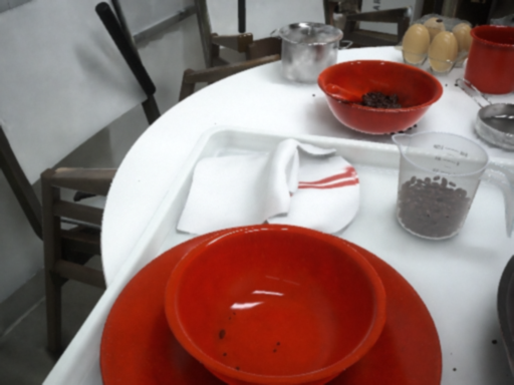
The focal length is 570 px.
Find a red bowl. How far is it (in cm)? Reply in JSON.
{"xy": [381, 78], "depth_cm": 81.7}
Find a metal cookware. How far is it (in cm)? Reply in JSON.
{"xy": [303, 32], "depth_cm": 87.7}
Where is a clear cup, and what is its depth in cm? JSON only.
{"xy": [430, 163], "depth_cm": 59.3}
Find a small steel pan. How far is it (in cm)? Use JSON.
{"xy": [496, 126], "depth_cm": 76.9}
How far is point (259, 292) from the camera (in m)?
0.486
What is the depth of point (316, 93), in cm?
85.5
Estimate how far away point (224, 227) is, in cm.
57.1
